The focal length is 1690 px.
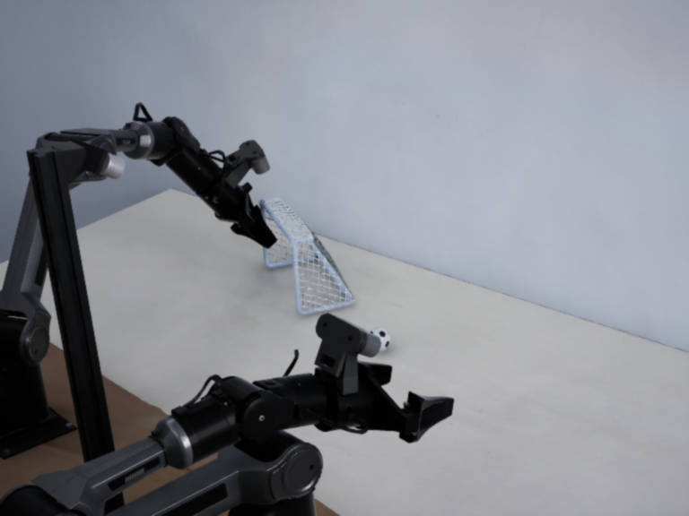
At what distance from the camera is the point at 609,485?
2.077 metres

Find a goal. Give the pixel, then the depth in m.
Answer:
(338, 279), 2.576 m

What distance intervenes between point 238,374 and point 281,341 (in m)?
0.107

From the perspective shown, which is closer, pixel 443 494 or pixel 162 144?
pixel 443 494

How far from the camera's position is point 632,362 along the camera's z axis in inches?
92.50

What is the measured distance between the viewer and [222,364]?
246.0 cm

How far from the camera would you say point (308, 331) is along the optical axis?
253.0 cm

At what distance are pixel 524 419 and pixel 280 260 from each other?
66.7 cm

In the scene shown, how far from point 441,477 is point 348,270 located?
645 millimetres

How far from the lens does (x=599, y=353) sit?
2382 millimetres

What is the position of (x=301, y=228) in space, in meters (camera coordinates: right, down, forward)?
(-0.066, -0.045, 2.608)

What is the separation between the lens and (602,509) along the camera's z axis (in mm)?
2031

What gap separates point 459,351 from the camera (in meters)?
2.426

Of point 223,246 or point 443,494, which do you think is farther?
point 223,246

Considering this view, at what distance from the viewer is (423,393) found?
7.629ft

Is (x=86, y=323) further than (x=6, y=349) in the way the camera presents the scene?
No

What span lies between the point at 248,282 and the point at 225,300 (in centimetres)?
6.7

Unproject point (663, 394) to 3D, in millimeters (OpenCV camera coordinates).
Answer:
(426, 183, 2262)
